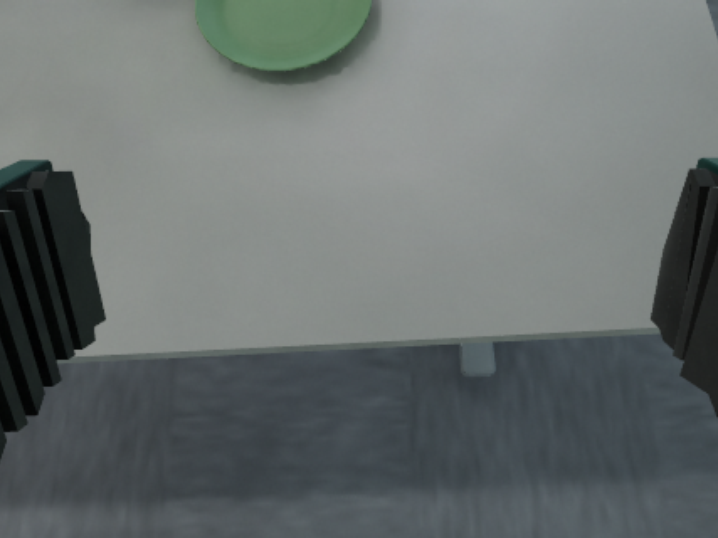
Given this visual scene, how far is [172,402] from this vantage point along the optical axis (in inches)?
48.20

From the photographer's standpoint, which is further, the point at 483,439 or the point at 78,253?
the point at 483,439

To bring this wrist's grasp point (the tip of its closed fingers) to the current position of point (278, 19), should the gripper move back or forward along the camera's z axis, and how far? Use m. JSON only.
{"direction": "forward", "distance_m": 0.513}

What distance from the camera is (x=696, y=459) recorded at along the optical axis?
1.15 m

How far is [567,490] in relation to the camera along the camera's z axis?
114.0cm

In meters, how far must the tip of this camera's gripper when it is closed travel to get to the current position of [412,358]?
1.18

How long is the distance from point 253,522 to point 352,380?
34.1cm

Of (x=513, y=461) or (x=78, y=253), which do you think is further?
(x=513, y=461)

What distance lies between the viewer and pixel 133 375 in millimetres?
1246

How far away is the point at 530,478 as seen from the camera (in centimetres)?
114.9

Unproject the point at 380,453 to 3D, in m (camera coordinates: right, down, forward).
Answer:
(0.045, 0.379, 1.175)

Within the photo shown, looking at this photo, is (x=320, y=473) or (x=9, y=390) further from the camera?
(x=320, y=473)

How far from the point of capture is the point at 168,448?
3.914ft

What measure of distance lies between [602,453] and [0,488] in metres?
1.24

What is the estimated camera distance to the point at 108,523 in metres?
1.15

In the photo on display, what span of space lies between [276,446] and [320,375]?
0.558 ft

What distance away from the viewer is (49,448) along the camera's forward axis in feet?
3.94

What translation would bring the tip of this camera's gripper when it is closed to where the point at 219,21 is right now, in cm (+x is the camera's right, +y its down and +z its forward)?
(-14.6, -25.3, 51.1)

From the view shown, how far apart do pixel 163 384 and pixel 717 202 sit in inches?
50.67

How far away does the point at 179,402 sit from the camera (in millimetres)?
1224

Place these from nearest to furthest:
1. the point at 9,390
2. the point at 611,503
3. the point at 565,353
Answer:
the point at 9,390
the point at 611,503
the point at 565,353

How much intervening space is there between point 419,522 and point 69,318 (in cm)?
117.5

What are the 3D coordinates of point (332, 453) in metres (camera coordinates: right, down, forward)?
(-0.055, 0.380, 1.179)

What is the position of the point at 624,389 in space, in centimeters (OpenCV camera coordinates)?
(56.0, 25.3, 120.1)

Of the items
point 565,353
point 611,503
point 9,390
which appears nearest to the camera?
point 9,390

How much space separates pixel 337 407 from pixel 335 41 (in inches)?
32.36

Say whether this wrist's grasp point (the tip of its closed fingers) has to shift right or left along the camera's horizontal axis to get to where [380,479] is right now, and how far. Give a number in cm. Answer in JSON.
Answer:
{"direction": "right", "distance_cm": 4.2}
